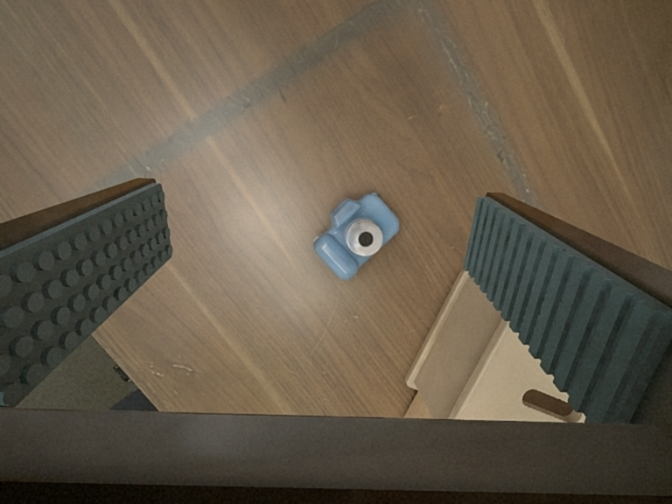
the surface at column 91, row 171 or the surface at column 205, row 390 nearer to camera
the surface at column 91, row 171

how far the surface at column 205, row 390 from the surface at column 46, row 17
~386 mm

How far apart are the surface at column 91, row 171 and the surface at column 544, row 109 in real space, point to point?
~456 mm

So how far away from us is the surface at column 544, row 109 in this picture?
~363 mm

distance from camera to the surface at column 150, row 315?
~369 mm

